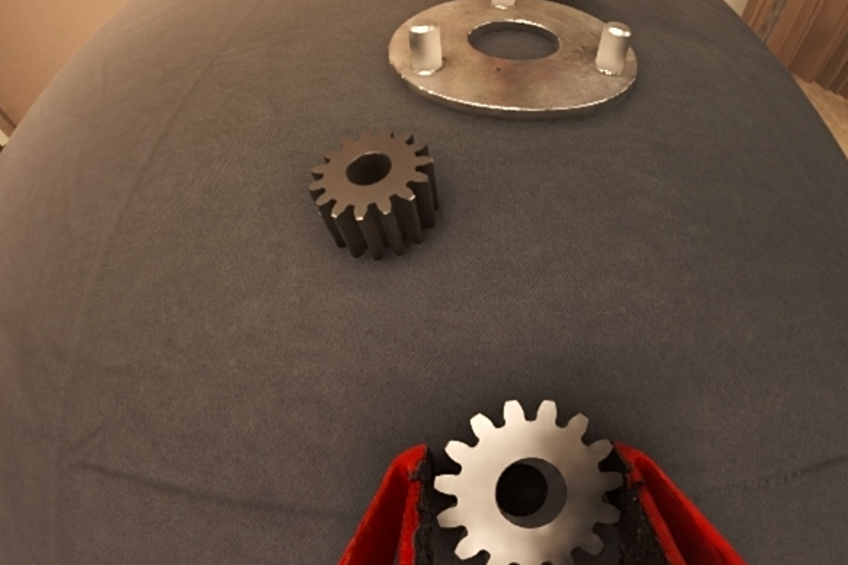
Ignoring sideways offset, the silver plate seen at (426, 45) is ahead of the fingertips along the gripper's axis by 10.4 cm.
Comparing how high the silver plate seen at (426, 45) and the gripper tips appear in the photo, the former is higher.
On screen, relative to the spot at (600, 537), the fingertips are higher.
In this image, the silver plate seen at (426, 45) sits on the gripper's left.
